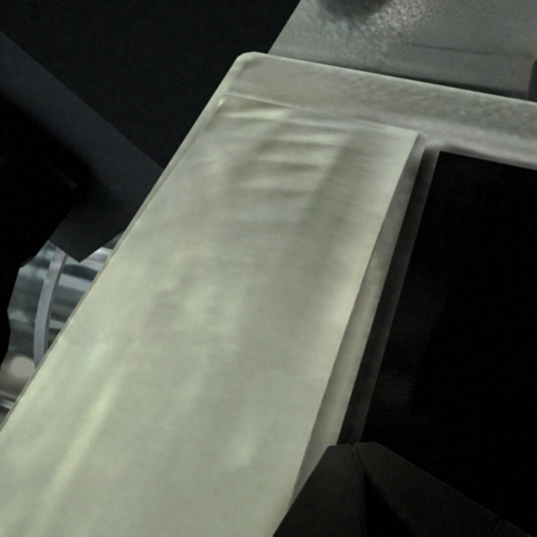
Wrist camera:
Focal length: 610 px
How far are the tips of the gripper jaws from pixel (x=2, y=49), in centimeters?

26.0 cm

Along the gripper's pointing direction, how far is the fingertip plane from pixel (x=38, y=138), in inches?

8.7 in

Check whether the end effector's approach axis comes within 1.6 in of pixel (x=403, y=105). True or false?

false

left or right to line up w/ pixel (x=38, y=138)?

left

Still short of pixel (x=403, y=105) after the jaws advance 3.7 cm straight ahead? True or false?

true

